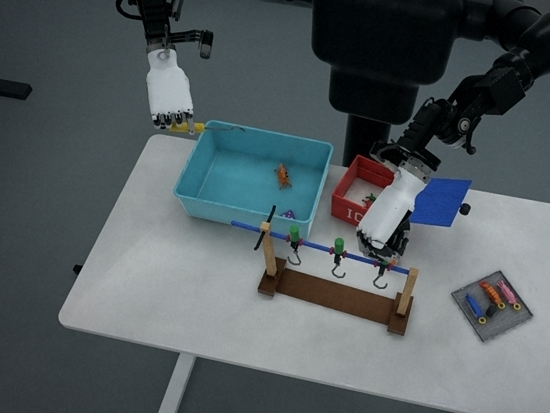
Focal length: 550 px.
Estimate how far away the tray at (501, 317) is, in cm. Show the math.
True size ≈ 12.2 cm
Opposite edges: (476, 280), (508, 329)
Size in the image = √((508 - 476)² + (329 - 280)²) = 59 px
Depth = focal length × true size / size in the image = 550 × 12.2 / 59 = 113.7 cm
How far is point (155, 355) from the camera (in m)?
1.838
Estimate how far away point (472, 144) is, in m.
2.375
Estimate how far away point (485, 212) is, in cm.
130.5
